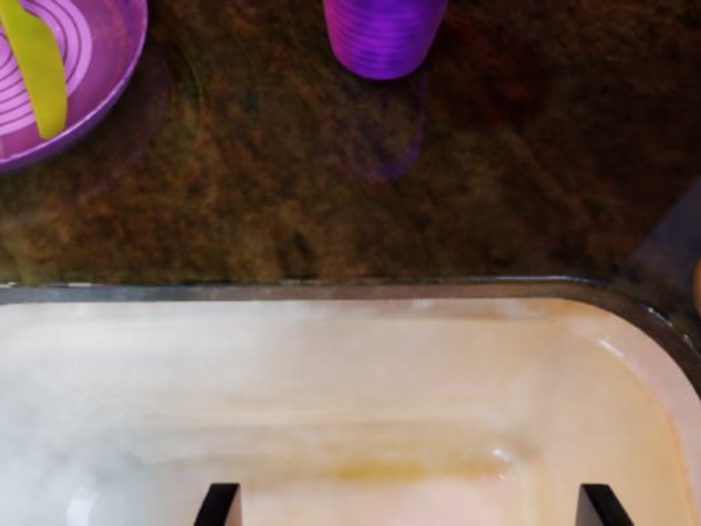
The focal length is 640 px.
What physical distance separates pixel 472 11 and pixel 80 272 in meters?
0.272

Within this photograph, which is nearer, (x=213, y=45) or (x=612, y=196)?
(x=612, y=196)

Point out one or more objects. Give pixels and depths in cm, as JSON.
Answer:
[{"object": "yellow-green utensil", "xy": [36, 45], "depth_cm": 34.5}]

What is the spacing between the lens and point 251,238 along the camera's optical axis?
1.036ft

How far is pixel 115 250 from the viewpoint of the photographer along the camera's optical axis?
12.20 inches

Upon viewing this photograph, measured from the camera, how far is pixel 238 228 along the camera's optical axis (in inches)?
12.53

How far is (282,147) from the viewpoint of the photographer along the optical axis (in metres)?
0.340

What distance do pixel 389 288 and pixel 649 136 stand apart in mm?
176

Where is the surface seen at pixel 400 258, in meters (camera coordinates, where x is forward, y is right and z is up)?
(0.315, 0.025, 0.002)

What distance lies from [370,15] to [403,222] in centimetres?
10.2

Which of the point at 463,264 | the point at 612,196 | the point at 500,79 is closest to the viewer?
the point at 463,264

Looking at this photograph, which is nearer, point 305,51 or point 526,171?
point 526,171

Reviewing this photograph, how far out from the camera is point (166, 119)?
13.59 inches

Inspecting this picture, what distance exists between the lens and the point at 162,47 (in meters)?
0.367

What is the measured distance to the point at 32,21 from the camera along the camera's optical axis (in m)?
0.348

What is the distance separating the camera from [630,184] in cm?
34.0

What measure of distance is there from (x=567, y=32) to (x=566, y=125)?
2.85 inches

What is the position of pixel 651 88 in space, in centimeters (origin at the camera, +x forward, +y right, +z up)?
(37.1, 17.7, 10.2)
